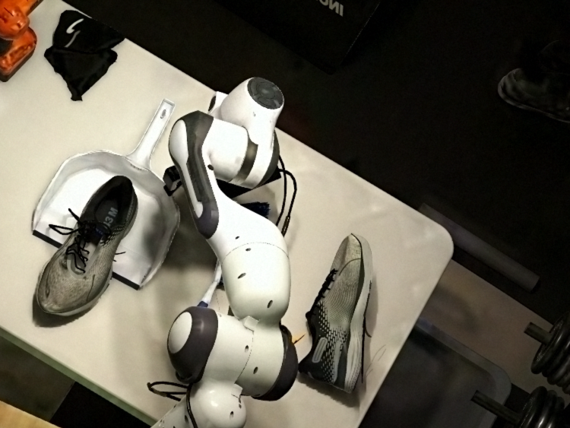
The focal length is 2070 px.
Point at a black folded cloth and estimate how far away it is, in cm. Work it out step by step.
Position in the image: (71, 30)
Edges: (57, 26), (124, 39)
Size in pixels = sqrt((124 - 57)^2 + (39 - 26)^2) = 68 px
Physical size ≈ 12.9 cm
Depth = focal length * physical size / size in pixels = 2070 * 12.9 / 68 = 392.7 cm
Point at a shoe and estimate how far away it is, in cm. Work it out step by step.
Position in the image: (517, 93)
Edges: (532, 112), (537, 71)
Size in pixels = sqrt((537 - 532)^2 + (112 - 71)^2) = 41 px
Physical size ≈ 9.9 cm
Depth = focal length * physical size / size in pixels = 2070 * 9.9 / 41 = 499.8 cm
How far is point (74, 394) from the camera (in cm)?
458.9
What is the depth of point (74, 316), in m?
3.740
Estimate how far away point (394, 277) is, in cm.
385.7
